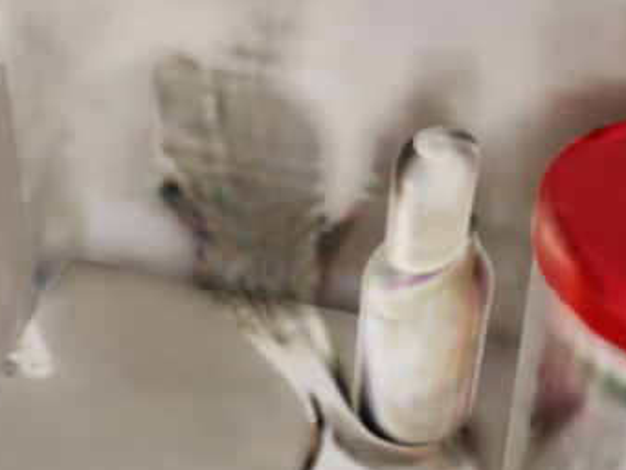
(1) Depth check: which is nearer the camera, the small white bottle at (391, 401) or the spot at (542, 430)?
Solution: spot at (542, 430)
(2) How far off is the spot at (439, 10) from whoever took this picture, in inches?
Solution: 8.8
(3) Depth check: which is nearer the camera, the spot at (232, 314) or the spot at (390, 245)?
Solution: spot at (390, 245)
(4) If I'm looking through this camera, how far away is the spot at (329, 408), in inches?
Solution: 9.8
